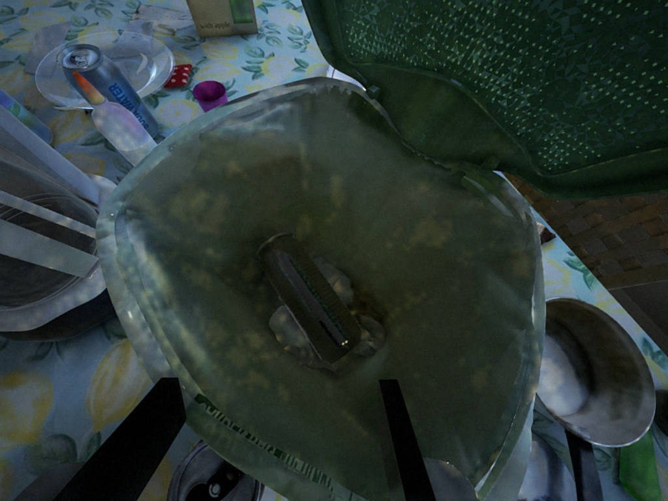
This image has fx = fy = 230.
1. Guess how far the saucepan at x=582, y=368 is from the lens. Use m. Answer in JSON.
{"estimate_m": 0.336}
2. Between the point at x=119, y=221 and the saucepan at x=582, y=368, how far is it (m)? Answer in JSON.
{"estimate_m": 0.560}
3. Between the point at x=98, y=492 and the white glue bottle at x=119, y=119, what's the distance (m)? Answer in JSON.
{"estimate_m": 0.416}
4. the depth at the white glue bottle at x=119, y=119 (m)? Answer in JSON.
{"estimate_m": 0.315}
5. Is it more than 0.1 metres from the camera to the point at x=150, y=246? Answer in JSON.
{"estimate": true}
